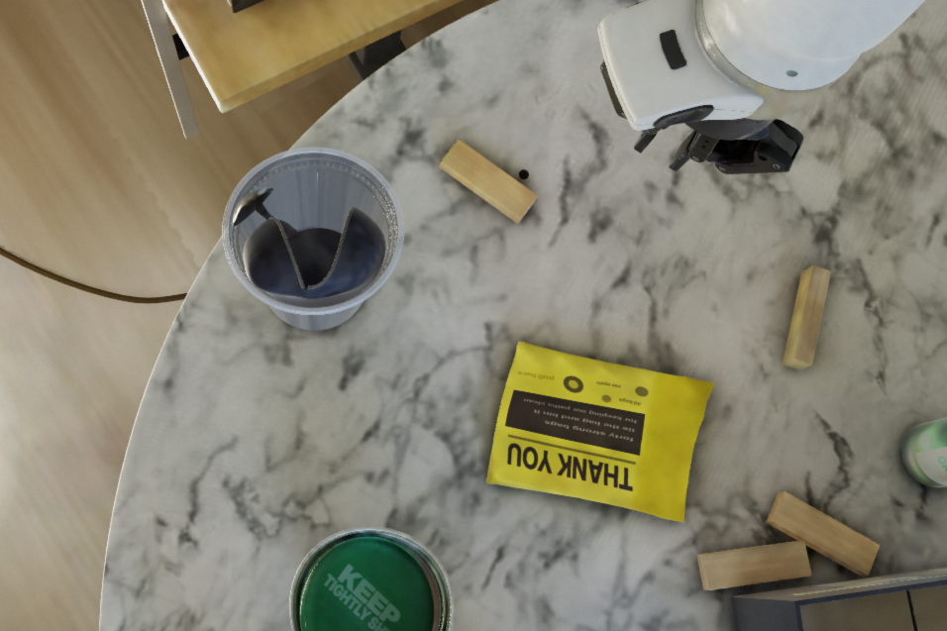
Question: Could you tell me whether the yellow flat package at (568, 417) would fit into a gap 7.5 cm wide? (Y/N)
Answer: N

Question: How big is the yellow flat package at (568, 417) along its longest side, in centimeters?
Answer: 14.2

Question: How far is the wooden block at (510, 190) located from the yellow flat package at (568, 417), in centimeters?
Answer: 17.5

